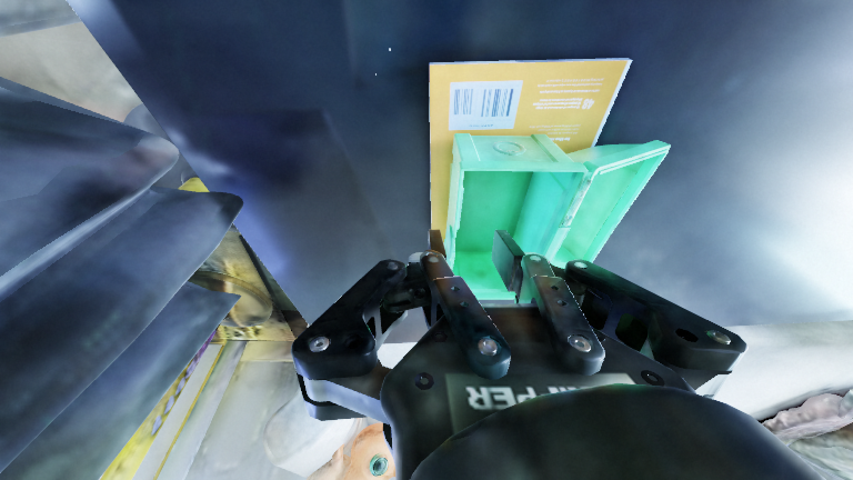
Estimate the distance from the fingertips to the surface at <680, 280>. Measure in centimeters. The gap is 36.7 cm.
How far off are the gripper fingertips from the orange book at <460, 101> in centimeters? Something like 10.1 cm.
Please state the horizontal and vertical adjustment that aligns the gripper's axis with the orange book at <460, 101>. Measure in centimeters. The gripper should go 0.1 cm to the right and 8.2 cm up.
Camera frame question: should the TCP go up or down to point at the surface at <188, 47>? Up, toward the surface at <188, 47>.
